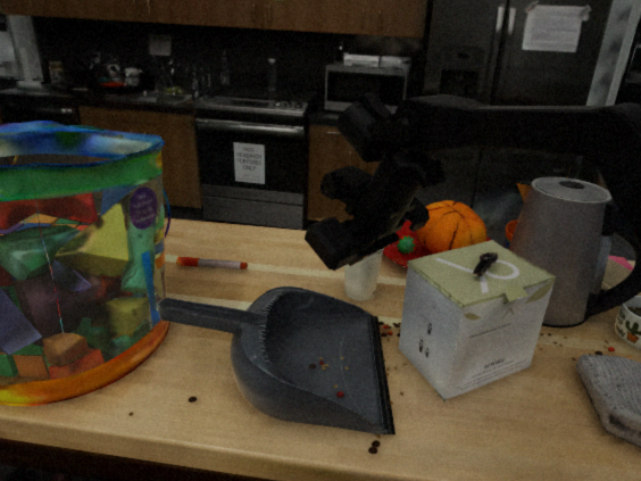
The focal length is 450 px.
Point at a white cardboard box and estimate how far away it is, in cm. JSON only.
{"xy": [485, 314], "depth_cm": 54.9}
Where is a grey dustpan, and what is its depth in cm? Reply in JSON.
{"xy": [259, 370], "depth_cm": 52.9}
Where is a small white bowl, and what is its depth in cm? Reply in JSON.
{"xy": [625, 318], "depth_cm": 70.2}
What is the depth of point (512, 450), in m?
0.52
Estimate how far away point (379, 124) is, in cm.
48.1
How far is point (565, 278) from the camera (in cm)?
70.8
